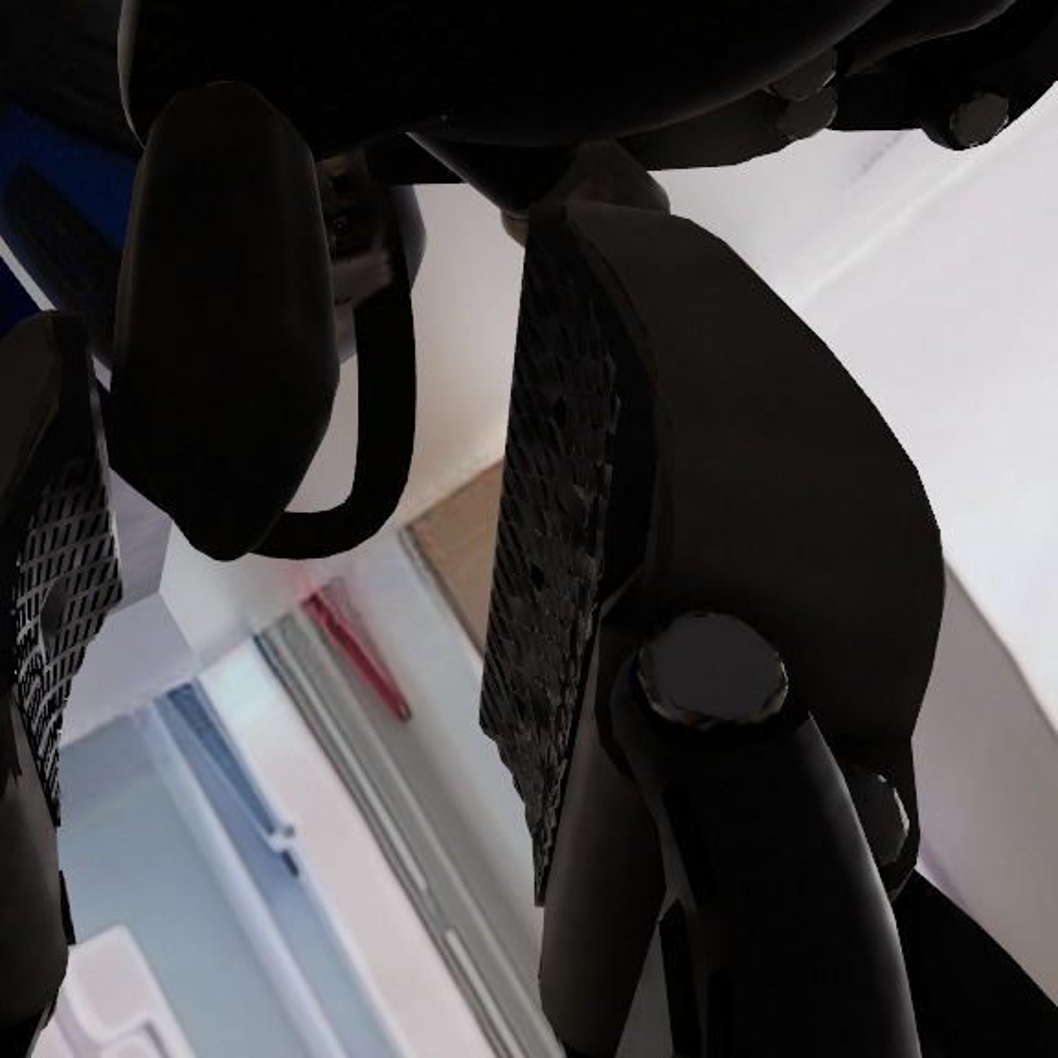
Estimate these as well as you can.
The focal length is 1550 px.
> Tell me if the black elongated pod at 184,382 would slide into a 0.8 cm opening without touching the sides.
no
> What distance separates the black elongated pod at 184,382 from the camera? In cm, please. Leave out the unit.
12.0
